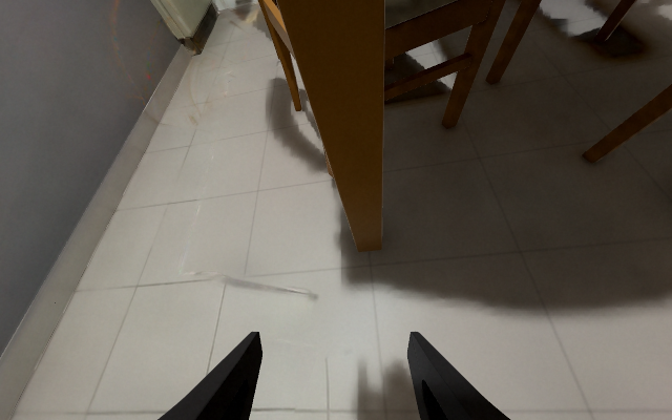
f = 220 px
Looking at the image, does the point at 356,233 sit to the right of the end effector?
1: Yes
2: No

1

Give the two-axis move, ignoring depth, that centers the gripper on the point at 336,18.
1: 0.001 m to the right, 0.149 m up
2: 0.001 m to the right, 0.149 m down

1

Exercise: find the lateral displacement from the fingertips to the point at 331,47.

0.003 m to the left

